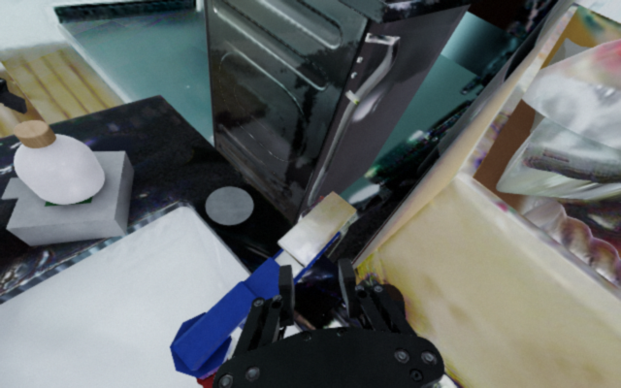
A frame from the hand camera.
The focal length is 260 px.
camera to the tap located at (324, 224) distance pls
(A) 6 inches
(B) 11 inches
(B) 11 inches
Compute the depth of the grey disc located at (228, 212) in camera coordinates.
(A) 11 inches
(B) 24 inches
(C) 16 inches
(C) 16 inches
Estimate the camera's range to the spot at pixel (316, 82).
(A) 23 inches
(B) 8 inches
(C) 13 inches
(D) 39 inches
(A) 23 inches
